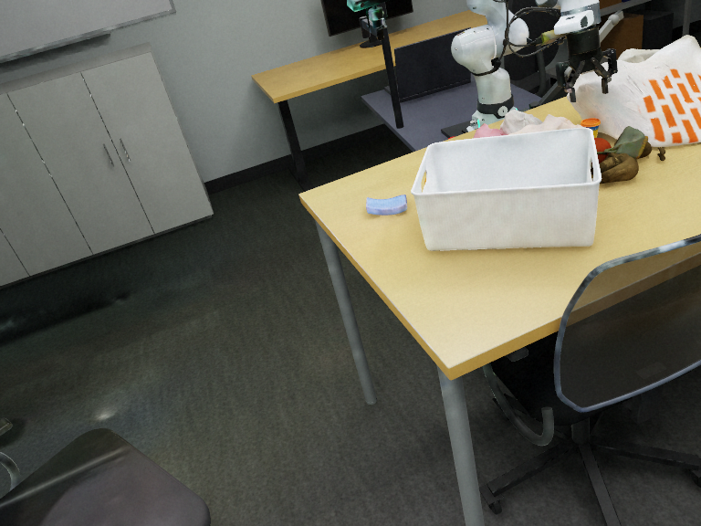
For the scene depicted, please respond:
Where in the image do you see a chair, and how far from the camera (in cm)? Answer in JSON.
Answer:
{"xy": [658, 331], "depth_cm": 111.2}

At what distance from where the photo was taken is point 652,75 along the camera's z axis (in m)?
1.526

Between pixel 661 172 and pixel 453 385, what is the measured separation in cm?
78.2

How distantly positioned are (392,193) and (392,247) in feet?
0.952

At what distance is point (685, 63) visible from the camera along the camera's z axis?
155.1cm

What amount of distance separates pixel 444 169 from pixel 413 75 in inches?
51.45

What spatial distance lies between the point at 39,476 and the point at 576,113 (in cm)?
185.6

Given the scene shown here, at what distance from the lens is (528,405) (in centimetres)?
134.1

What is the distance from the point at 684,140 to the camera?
146.7 cm

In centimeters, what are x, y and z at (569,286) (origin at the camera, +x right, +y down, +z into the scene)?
(42.3, 4.5, 110.7)

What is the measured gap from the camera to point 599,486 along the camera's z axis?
1.552m

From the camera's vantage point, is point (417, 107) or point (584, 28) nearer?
point (584, 28)

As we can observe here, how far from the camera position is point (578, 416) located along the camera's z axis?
129.3 cm

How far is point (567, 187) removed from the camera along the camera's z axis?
1.116 m

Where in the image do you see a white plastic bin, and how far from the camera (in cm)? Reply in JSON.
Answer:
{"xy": [545, 209], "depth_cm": 116.0}

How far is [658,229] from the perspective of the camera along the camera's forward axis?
1.198 metres

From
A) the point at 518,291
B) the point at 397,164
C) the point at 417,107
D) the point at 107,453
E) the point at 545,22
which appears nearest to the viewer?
the point at 518,291

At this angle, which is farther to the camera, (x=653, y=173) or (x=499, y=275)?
(x=653, y=173)

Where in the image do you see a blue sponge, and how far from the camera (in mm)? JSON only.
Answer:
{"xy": [386, 205], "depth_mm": 1515}

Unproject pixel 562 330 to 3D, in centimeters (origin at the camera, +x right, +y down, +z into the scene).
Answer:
(38.2, 12.1, 103.0)
